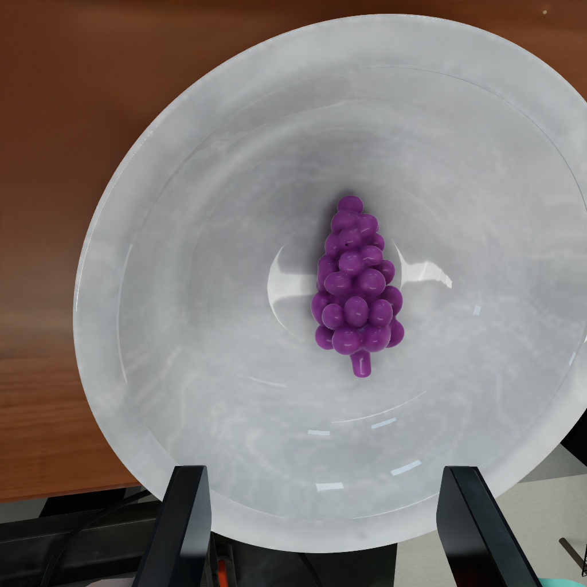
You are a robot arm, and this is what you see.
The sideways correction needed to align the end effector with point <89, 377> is 7.7 cm left.
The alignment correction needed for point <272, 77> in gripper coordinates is 1.4 cm left and 10.2 cm up.
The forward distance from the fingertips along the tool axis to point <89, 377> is 3.5 cm.
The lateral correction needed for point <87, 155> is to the left.
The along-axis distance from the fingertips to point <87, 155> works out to 10.4 cm.
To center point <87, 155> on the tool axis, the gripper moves 9.7 cm left and 7.8 cm up.
